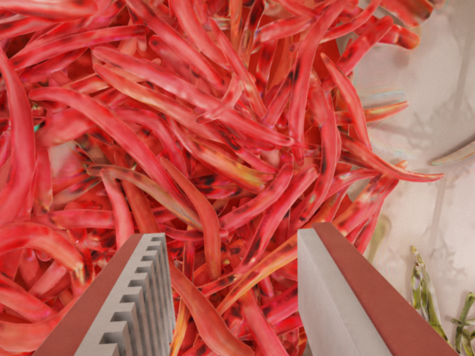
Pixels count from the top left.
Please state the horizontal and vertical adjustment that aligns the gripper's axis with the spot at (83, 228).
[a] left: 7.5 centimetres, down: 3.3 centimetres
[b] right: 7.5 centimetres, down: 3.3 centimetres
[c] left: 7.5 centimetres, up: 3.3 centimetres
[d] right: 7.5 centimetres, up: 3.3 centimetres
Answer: a
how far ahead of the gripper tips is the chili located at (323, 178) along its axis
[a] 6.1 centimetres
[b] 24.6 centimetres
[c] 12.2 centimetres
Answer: c
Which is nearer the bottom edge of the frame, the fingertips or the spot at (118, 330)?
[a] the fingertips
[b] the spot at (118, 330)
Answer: b
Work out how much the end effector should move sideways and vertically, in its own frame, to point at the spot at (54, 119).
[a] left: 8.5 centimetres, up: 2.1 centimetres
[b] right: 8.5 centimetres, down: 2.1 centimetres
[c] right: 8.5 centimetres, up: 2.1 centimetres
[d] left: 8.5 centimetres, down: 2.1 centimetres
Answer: a
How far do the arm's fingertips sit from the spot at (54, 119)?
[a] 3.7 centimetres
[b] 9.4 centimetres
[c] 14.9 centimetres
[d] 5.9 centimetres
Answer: c
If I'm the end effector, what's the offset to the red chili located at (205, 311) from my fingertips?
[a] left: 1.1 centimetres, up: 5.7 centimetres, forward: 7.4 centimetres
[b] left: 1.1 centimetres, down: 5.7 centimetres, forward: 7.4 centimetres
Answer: b
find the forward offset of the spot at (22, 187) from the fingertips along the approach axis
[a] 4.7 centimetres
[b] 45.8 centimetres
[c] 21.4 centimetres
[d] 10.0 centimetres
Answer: d
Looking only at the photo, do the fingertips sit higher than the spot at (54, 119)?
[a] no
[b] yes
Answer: a
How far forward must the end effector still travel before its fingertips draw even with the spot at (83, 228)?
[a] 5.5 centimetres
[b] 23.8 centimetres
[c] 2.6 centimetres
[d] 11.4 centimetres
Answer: d
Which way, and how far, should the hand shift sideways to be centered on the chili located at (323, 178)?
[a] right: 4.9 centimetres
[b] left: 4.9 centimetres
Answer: a
